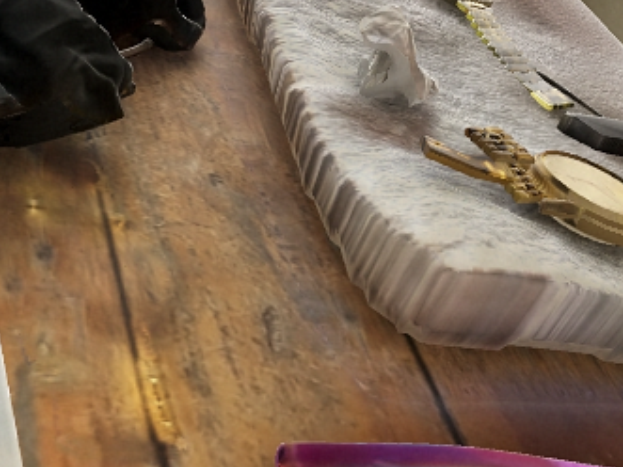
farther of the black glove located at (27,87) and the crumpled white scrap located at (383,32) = The crumpled white scrap
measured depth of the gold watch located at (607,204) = 28 centimeters
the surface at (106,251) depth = 24 centimeters
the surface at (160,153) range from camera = 28 centimeters
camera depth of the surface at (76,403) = 19 centimeters
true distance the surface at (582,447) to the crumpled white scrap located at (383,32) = 14 centimeters
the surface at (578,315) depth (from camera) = 26 centimeters
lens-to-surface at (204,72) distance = 33 centimeters
